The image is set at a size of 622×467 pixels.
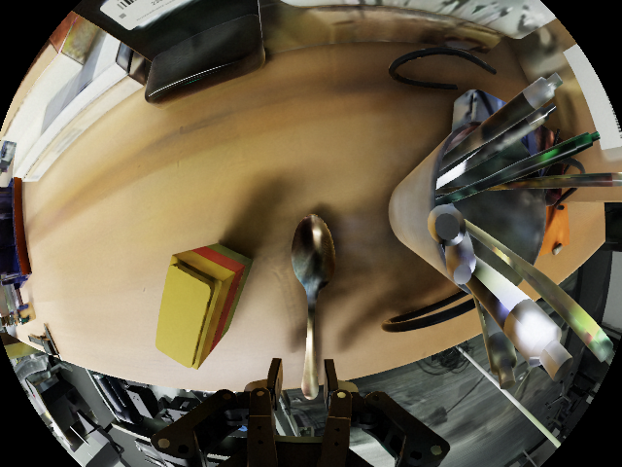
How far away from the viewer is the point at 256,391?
0.104 metres

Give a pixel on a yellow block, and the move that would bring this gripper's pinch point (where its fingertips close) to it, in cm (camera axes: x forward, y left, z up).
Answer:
(182, 329), offset (-5.0, 6.2, 5.1)

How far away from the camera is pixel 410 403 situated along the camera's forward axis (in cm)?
116.3

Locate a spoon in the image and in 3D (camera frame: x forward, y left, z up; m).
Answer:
[314,270], at (0.156, -0.002, -0.026)

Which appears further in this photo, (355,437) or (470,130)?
(355,437)

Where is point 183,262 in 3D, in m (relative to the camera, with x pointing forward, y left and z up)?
(0.101, 0.065, -0.014)

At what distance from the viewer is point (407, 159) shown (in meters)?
0.152

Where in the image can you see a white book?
(114, 71)

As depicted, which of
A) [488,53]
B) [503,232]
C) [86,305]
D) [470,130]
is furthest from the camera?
[86,305]

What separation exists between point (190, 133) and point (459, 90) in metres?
0.240

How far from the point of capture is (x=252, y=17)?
4.76 inches

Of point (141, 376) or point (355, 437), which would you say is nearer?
point (141, 376)

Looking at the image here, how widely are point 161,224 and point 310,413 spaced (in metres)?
1.583

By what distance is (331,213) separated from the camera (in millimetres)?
156

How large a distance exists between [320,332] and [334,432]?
0.091 meters

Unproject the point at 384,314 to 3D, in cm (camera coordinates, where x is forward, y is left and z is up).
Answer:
(16.0, -5.7, -6.3)

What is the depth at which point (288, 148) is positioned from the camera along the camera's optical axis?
154 mm

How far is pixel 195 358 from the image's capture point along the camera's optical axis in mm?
105

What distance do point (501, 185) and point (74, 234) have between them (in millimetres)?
392

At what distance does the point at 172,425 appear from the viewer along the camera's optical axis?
0.066 metres
